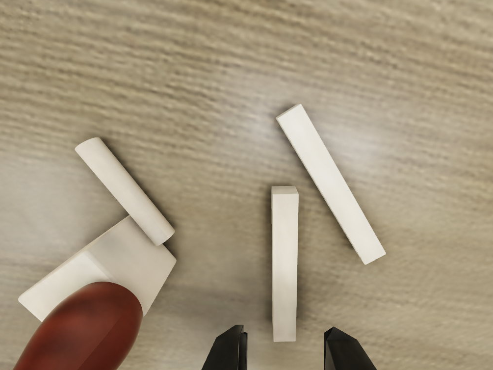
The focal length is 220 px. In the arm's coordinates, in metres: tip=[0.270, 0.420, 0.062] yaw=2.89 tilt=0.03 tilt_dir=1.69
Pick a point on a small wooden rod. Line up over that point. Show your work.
Small wooden rod: pixel (120, 185)
Going straight down, the gripper lands at: (282, 327)
Offset right in the picture ≈ -0.062 m
Offset up in the picture ≈ 0.065 m
Picture right, in the arm's axes = (cos(yaw), sin(yaw)) = (cos(2.89), sin(2.89)) = (-0.969, 0.249)
Picture up, in the arm's axes = (-sin(yaw), cos(yaw)) = (-0.249, -0.969)
Move = offset right × picture right + offset up × picture up = -0.062 × (-0.969, 0.249) + 0.065 × (-0.249, -0.969) = (0.044, -0.078) m
Target = tip + move = (0.270, 0.420) + (0.044, -0.078) = (0.314, 0.342) m
Length of the move = √(0.044² + (-0.078)²) = 0.090 m
Lined up to begin with (within 0.02 m)? 0.090 ≥ 0.02, so no
